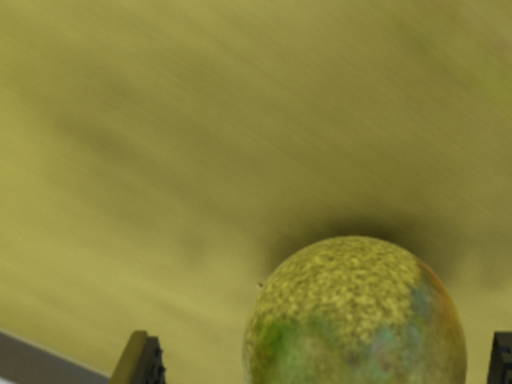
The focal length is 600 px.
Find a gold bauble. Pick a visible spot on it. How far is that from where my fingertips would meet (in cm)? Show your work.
Where the fingertips would meet: pixel (330, 372), depth ≈ 13.2 cm
Gold bauble: pixel (360, 315), depth ≈ 11.6 cm
Ahead = object depth - fingertip depth = 11.6 - 13.2 = -1.6 cm
Right of the fingertips ≈ 0.6 cm
Down from the fingertips ≈ -1.8 cm
Distance = √(ahead² + right² + down²) = √((-1.6)² + 0.6² + (-1.8)²) = 2.5 cm
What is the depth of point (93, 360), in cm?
20.6
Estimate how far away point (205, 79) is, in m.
0.12
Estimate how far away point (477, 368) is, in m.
0.19
